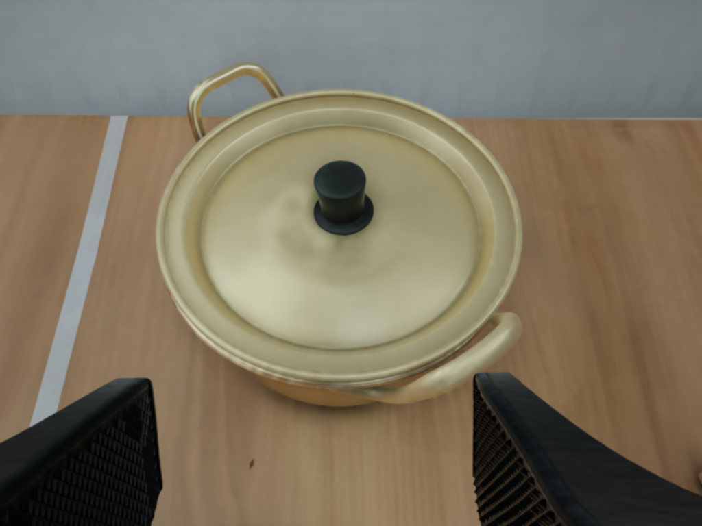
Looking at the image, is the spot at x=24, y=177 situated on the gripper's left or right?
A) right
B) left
B
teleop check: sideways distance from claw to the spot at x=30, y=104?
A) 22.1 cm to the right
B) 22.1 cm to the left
B
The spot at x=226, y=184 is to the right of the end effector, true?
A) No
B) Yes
A
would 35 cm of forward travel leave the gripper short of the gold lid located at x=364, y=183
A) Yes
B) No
B
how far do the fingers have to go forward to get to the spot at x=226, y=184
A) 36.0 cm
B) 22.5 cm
B
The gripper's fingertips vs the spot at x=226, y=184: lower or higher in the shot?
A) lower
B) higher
A
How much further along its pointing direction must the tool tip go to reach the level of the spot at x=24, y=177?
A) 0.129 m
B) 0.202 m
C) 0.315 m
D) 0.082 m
C
